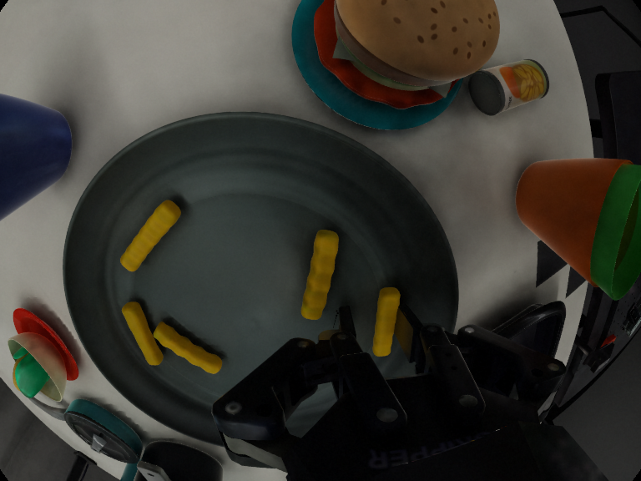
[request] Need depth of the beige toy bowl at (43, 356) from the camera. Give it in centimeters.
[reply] 13.4 cm
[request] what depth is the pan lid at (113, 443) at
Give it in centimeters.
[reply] 19.6 cm
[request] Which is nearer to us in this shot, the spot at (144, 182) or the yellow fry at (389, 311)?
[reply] the spot at (144, 182)
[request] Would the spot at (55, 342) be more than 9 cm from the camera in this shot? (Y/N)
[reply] Y
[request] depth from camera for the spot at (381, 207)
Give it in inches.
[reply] 5.6 in
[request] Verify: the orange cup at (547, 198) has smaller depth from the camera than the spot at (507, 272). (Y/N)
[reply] Y
